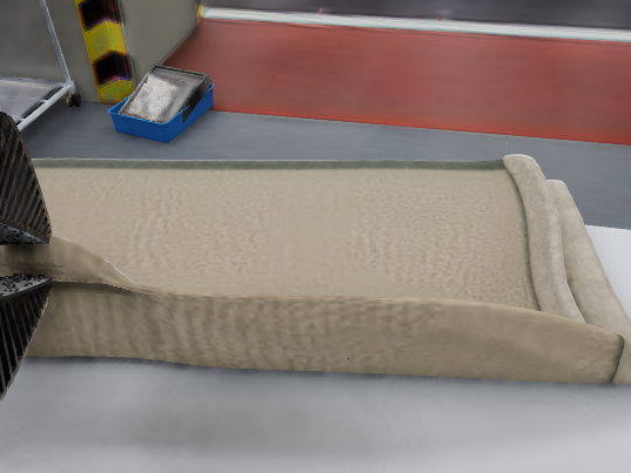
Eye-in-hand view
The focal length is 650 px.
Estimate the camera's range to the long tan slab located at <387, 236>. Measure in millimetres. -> 282 millimetres
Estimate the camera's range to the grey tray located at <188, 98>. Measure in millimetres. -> 1982 millimetres
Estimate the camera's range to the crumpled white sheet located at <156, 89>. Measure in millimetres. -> 1979 millimetres
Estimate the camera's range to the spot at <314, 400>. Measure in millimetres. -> 220 millimetres
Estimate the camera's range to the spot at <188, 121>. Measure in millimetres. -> 2018 millimetres
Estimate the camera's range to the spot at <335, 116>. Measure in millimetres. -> 2069 millimetres
